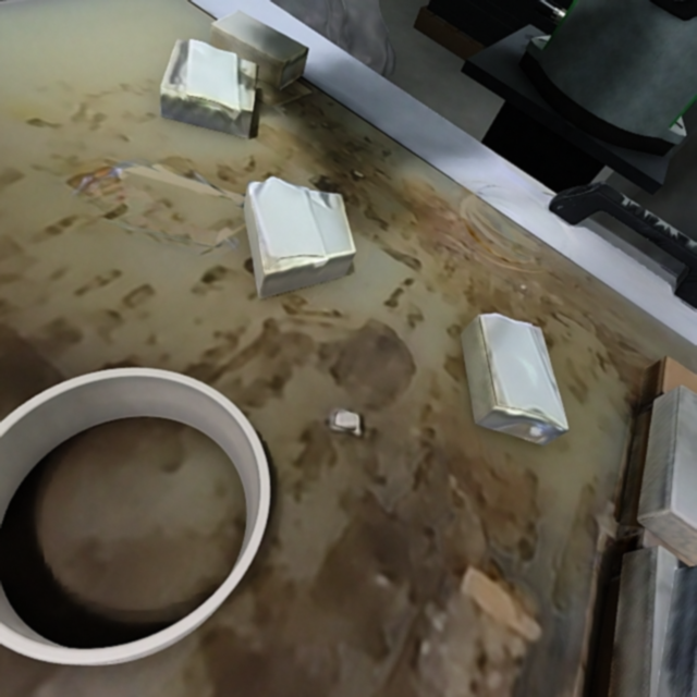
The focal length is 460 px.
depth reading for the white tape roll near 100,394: 15.1 cm
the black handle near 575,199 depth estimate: 36.5 cm
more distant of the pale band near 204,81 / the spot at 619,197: The spot at 619,197
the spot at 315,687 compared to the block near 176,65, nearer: The spot at 315,687
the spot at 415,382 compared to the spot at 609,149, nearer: The spot at 415,382
